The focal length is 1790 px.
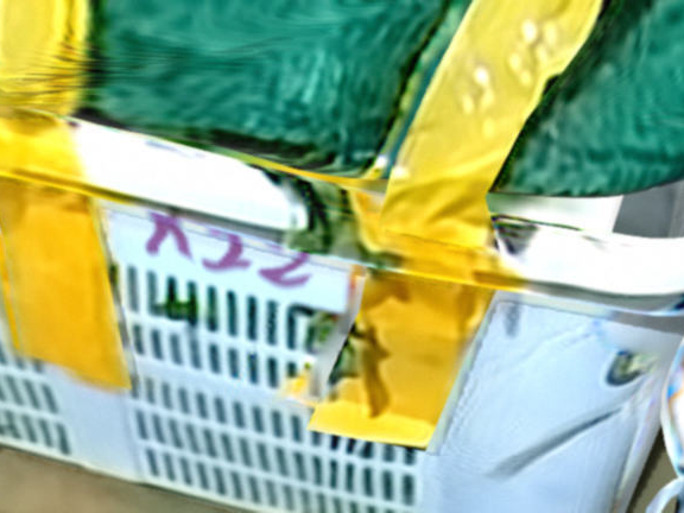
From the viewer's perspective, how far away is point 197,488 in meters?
1.11

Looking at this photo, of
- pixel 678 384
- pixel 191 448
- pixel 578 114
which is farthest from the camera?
pixel 191 448

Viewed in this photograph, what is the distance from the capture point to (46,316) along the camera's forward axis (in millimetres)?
974

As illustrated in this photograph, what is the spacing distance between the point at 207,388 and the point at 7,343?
12.3 cm

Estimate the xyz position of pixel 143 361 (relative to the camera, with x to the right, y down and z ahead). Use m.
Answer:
(-0.111, 0.059, 1.000)

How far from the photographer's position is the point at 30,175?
0.85m

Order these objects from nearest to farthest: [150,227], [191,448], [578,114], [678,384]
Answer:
1. [678,384]
2. [578,114]
3. [150,227]
4. [191,448]

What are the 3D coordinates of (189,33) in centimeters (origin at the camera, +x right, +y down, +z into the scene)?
(-6.7, -9.7, 78.0)

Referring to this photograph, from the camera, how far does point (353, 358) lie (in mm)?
896

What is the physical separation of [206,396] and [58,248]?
0.14 meters

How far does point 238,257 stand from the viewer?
899mm

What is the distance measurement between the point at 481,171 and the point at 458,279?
60mm

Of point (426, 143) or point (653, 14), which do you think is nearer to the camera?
point (426, 143)

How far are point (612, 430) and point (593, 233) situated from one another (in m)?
0.17

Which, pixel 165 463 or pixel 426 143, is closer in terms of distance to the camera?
pixel 426 143

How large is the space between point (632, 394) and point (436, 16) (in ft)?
0.78

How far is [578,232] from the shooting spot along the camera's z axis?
31.65 inches

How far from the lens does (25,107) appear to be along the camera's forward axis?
2.710ft

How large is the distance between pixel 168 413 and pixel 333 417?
143mm

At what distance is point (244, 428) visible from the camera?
40.49 inches

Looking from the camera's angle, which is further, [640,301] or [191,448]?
[191,448]

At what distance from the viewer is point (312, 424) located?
94.4 cm

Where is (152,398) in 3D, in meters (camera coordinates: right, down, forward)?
(-0.109, 0.082, 1.031)
